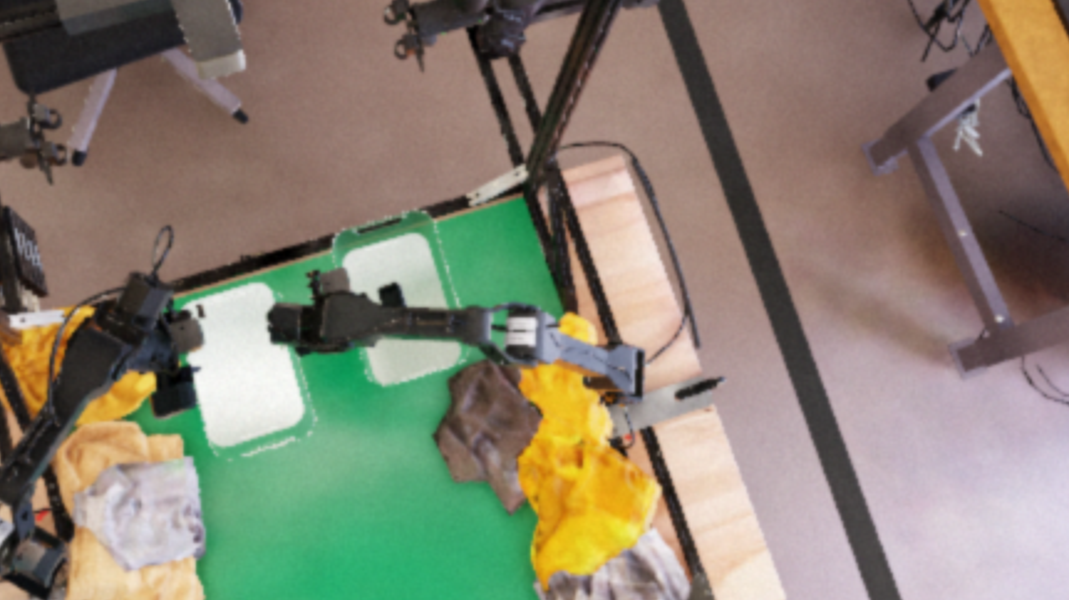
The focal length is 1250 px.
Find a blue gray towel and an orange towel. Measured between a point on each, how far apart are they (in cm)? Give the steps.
Blue gray towel: at (132, 494), depth ≈ 186.8 cm
Orange towel: at (579, 521), depth ≈ 192.3 cm
Offset across the image ≈ 67.5 cm
Depth offset = 192.3 − 186.8 = 5.5 cm
Total distance = √(offset across the image² + depth offset²) = √(67.5² + 5.5²) = 67.7 cm
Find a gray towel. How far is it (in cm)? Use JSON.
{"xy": [648, 593], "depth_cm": 190.4}
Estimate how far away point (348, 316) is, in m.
1.683
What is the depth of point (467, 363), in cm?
204.7
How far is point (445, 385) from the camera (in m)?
2.032
